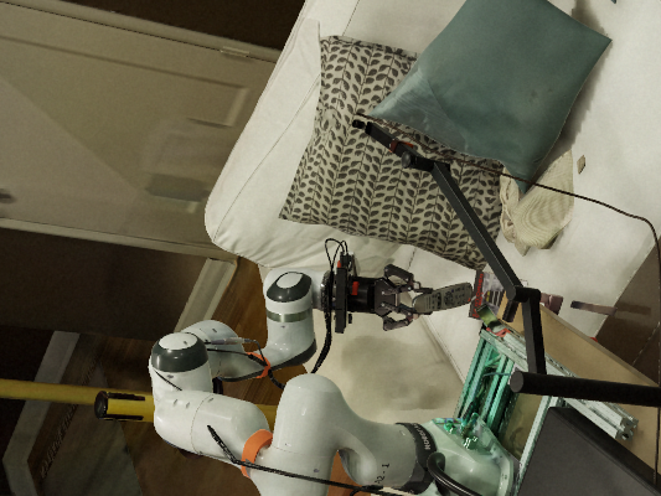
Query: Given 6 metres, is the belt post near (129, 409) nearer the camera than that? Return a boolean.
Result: true
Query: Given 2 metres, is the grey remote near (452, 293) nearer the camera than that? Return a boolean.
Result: false
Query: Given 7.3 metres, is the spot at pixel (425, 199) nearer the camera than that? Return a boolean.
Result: true
